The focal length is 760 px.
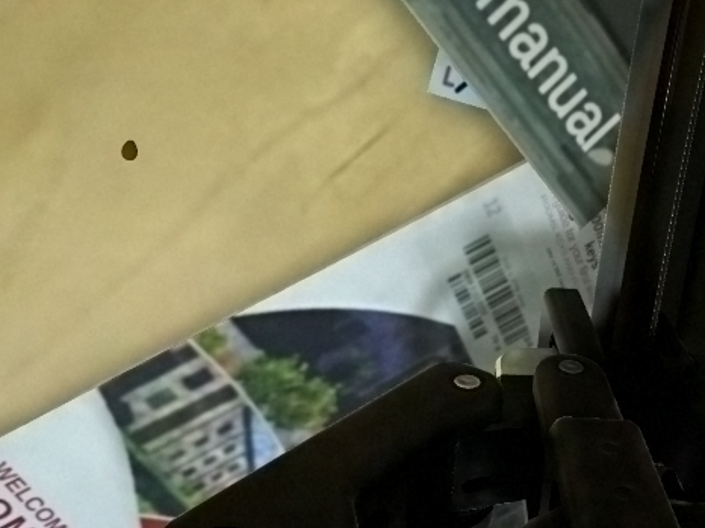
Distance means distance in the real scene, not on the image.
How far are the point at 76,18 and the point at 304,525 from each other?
0.165 meters

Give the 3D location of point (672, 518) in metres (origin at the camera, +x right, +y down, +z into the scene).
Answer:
(0.036, 0.028, 0.079)

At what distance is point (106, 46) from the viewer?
8.34 inches

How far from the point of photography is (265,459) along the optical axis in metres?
0.261

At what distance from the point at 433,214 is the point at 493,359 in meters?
0.060

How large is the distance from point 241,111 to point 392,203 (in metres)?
0.053

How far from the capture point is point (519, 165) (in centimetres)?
24.1

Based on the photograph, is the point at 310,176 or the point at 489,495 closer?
the point at 489,495

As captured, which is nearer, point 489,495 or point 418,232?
point 489,495

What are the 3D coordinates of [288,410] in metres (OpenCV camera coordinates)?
(-0.020, 0.049, 0.256)

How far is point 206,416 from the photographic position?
251 millimetres

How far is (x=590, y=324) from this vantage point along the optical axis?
0.143 metres

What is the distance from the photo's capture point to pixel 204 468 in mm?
257

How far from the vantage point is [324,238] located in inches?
9.50

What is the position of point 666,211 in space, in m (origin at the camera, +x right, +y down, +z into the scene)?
(0.050, -0.008, 0.115)

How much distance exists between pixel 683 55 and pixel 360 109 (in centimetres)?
13.2

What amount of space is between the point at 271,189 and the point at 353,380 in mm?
70

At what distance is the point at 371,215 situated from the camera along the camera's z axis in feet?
0.792

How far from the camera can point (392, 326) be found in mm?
252

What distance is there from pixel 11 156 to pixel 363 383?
0.400 ft
